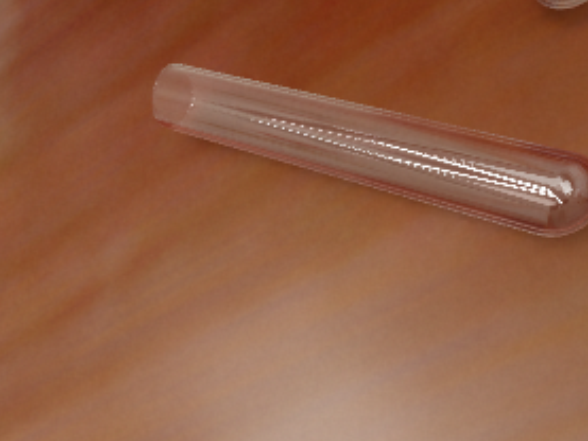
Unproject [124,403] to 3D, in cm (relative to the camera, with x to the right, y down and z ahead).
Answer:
(-3.2, 3.4, 9.4)

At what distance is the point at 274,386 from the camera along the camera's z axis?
0.086 metres

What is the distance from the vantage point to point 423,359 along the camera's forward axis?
8.1 cm

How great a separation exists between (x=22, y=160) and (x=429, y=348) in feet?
0.337

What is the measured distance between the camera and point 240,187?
10.4 cm

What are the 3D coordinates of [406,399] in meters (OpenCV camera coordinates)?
(0.016, 0.027, 0.079)

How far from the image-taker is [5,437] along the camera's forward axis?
0.099 metres

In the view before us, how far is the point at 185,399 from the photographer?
9.0cm

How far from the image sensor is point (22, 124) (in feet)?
0.437

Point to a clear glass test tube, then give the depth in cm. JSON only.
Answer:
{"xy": [236, 109], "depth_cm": 9.4}

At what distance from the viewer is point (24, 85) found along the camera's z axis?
0.454 feet

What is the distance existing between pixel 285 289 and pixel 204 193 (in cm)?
2.7

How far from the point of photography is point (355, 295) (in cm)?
8.8
